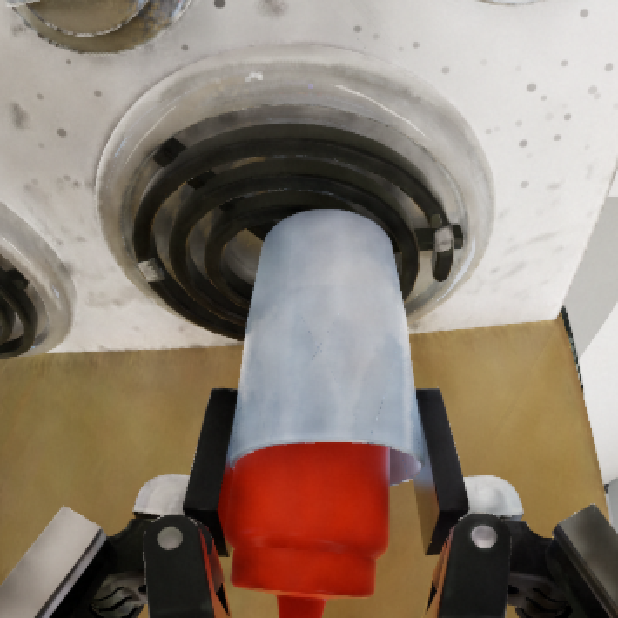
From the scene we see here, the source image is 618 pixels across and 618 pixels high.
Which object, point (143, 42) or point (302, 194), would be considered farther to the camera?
point (302, 194)

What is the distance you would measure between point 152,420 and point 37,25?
6.85 inches

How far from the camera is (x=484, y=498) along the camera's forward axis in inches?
3.60

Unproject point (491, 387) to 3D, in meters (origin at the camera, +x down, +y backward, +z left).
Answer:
(0.035, -0.201, -0.079)

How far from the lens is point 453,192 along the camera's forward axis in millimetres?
139

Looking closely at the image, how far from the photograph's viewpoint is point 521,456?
0.18 metres

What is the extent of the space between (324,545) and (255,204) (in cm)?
9.0

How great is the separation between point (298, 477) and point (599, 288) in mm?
1301

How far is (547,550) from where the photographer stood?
7.7 centimetres

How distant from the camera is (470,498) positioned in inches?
3.61

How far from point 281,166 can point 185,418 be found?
13.7 centimetres

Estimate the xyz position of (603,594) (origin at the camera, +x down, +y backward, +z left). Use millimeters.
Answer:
(49, -62, -48)

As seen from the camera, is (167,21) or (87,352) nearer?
(167,21)

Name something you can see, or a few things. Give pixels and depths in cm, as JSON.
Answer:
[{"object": "red squeeze bottle", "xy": [312, 517], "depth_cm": 8.5}, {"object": "blue cup", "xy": [343, 387], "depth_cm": 9.5}]

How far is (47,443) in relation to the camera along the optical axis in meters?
0.22

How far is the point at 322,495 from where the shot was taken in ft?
0.29

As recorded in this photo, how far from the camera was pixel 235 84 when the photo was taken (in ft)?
0.35

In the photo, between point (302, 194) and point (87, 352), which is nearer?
point (302, 194)
